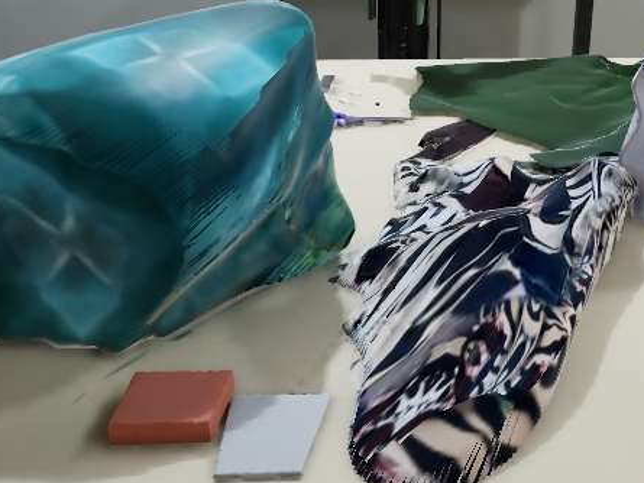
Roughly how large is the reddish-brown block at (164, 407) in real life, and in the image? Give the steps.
Actual size ≈ 9.7 cm
Endpoints: (115, 409), (227, 405)
Size in pixels = √((227 − 115)² + (409 − 405)²) = 112 px
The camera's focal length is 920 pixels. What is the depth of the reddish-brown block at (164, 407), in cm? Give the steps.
Distance from the camera = focal length × actual size / size in pixels = 920 × 9.7 / 112 = 79.7 cm
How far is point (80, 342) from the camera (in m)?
0.93
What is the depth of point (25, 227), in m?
0.88
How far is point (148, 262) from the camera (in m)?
0.88
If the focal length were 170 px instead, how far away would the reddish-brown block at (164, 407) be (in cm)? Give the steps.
Distance from the camera = focal length × actual size / size in pixels = 170 × 9.7 / 112 = 14.7 cm
